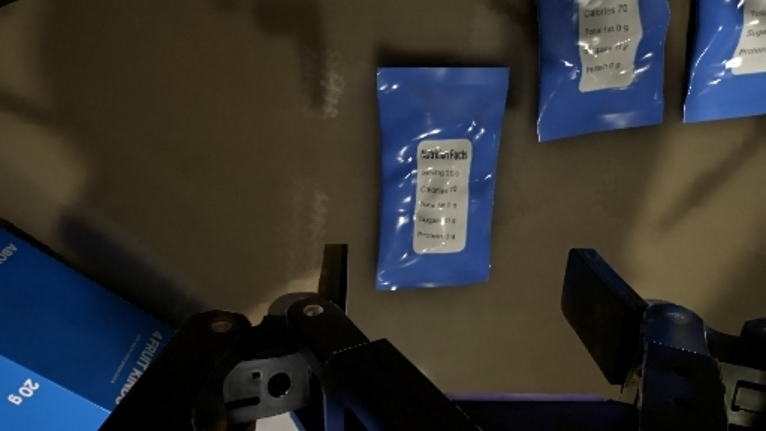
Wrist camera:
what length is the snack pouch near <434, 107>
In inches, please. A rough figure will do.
4 in end to end.
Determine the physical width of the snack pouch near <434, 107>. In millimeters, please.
Best guess: 46 mm.
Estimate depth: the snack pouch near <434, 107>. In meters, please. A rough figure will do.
Close to 0.20 m.
